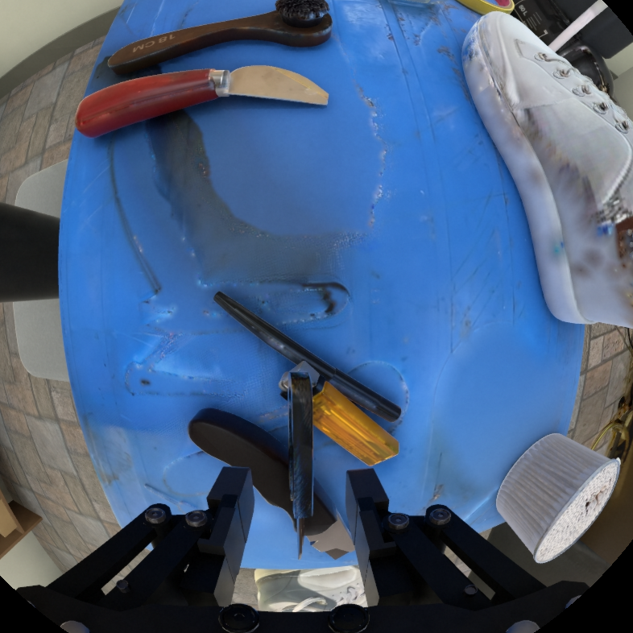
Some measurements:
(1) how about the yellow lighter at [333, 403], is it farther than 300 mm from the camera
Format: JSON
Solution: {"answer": false}
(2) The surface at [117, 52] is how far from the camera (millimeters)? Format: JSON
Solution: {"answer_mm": 111}
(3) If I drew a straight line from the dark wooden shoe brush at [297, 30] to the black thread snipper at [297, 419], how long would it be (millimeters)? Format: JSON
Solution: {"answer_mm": 234}
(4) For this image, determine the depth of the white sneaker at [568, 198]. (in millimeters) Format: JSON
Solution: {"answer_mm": 117}
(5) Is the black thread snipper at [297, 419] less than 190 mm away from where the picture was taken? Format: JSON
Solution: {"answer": true}
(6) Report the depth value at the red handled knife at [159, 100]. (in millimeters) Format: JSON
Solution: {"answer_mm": 116}
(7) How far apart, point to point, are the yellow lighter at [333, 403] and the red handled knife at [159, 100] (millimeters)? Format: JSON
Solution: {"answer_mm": 201}
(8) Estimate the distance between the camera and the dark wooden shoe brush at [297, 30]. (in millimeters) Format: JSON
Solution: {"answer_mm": 121}
